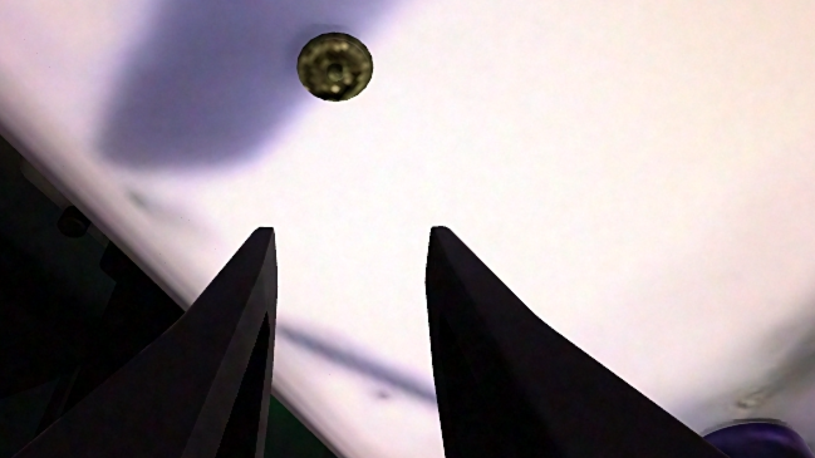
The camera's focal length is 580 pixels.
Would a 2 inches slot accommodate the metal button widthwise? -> yes
